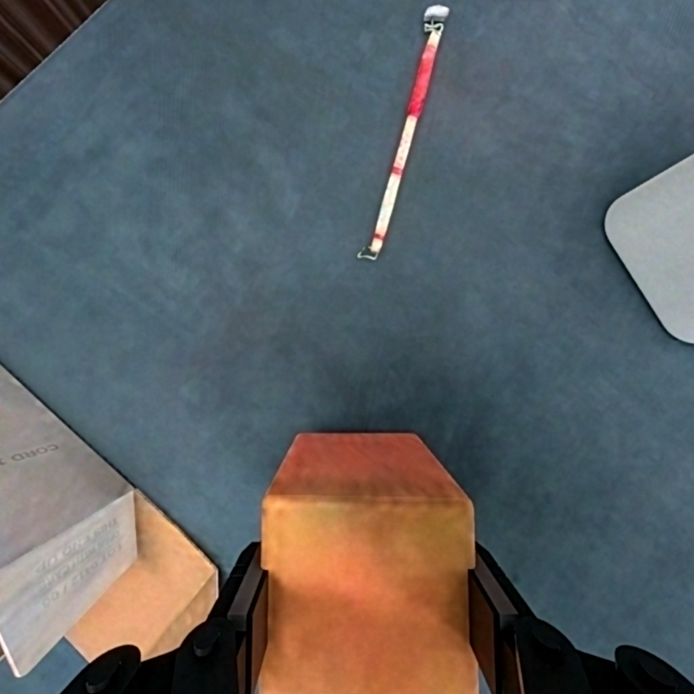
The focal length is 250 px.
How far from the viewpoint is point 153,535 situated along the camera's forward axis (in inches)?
6.95

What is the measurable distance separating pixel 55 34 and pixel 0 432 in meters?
0.431

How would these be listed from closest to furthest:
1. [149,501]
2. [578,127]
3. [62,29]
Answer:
[149,501] < [578,127] < [62,29]

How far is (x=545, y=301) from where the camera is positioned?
194mm

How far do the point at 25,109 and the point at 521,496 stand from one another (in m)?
0.477

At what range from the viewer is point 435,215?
0.194 meters

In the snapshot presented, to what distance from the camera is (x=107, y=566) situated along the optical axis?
152 millimetres

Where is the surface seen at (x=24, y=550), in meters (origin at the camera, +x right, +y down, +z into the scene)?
(-0.149, 0.093, 0.119)

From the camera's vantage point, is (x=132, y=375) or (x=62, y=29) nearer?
(x=132, y=375)

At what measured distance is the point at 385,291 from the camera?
0.191m

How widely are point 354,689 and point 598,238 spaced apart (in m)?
0.298

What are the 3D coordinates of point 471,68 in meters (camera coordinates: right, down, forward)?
(0.102, -0.230, 0.199)

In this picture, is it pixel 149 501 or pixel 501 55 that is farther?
pixel 501 55

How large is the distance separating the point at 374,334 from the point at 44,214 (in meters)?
0.265

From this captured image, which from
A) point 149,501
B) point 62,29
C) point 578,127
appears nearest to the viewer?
point 149,501

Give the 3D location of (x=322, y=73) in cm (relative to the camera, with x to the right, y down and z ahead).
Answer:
(-2.0, -22.3, 19.5)

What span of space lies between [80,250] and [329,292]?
0.189 meters

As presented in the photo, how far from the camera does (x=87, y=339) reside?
0.182 m

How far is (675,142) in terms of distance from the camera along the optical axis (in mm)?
202

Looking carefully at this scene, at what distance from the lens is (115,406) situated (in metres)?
0.181

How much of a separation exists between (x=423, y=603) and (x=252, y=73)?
336 mm

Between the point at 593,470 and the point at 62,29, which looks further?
the point at 62,29

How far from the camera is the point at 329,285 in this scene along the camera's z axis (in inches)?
7.46
